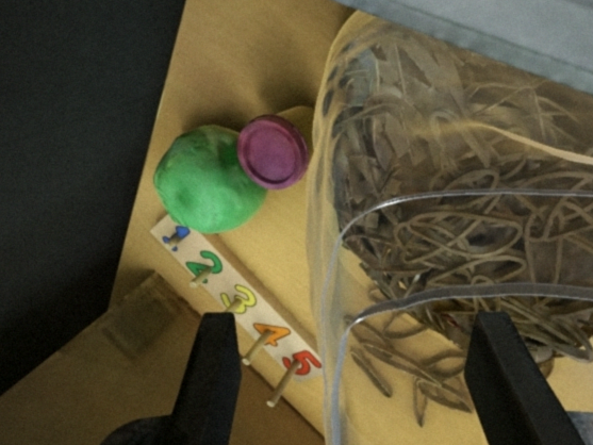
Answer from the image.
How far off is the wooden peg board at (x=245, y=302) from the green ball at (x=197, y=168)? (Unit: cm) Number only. 16.7
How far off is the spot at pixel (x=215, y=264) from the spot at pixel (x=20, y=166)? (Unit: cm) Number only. 16.9
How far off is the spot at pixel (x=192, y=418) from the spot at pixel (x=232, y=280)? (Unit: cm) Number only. 35.1
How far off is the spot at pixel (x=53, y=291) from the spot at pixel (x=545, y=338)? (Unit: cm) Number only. 49.6
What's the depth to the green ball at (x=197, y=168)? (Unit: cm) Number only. 31.5
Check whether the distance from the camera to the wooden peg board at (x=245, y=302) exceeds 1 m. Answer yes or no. no
